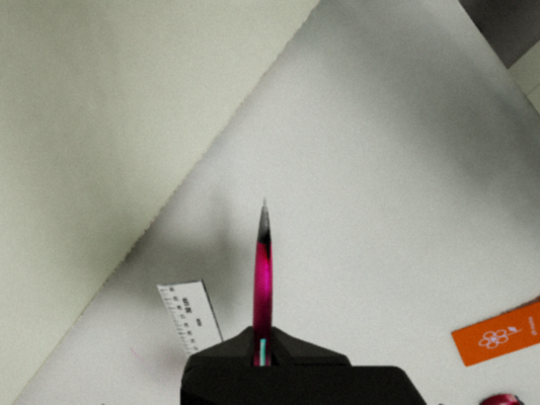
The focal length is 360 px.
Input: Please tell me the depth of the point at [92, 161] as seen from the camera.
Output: About 19.2 cm from the camera.
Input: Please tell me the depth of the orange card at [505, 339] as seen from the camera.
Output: About 31.8 cm from the camera.
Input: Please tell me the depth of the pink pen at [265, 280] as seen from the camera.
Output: About 16.1 cm from the camera.
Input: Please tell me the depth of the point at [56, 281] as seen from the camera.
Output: About 23.4 cm from the camera.
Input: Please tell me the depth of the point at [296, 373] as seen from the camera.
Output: About 11.0 cm from the camera.
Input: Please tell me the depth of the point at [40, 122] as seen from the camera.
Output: About 17.9 cm from the camera.
